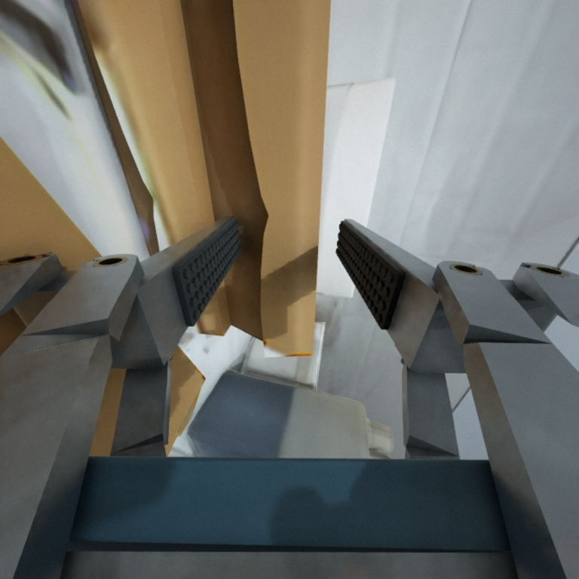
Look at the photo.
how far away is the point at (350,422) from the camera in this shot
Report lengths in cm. 22.7
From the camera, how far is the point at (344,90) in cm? 21.6
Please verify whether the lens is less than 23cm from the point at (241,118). yes
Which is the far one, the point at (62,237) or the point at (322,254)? point at (322,254)
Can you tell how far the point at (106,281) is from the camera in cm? 3.6
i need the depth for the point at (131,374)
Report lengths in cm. 5.2
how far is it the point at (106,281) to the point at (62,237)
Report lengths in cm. 4.8
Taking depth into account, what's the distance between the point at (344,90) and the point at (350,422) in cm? 34.8
